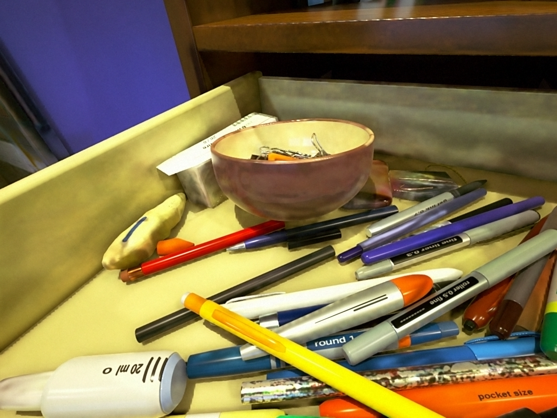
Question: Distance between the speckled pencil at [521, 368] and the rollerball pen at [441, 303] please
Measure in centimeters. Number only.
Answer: 3.3

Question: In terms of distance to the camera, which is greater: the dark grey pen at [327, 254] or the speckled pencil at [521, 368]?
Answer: dark grey pen

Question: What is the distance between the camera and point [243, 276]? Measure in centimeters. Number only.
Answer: 16.5

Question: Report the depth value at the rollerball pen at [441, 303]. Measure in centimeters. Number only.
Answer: 11.9

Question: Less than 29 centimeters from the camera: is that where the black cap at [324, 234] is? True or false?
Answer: true

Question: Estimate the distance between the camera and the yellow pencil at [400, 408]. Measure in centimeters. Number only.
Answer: 8.6

